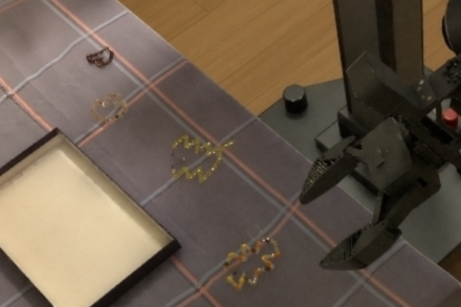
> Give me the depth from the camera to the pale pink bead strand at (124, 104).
4.7 feet
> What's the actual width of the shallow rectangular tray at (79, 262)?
0.6 feet
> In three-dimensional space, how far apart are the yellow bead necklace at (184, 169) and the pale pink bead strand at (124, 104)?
0.6 feet
